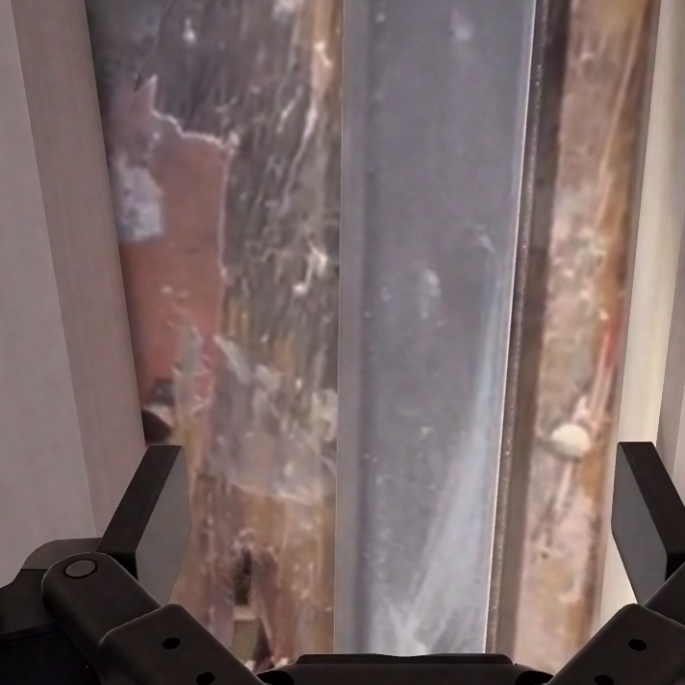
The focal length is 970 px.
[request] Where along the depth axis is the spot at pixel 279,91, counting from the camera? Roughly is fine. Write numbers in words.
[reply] twenty-five centimetres
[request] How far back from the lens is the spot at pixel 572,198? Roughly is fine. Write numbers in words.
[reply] twenty-six centimetres
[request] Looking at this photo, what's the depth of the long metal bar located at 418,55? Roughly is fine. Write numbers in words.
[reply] twenty-four centimetres
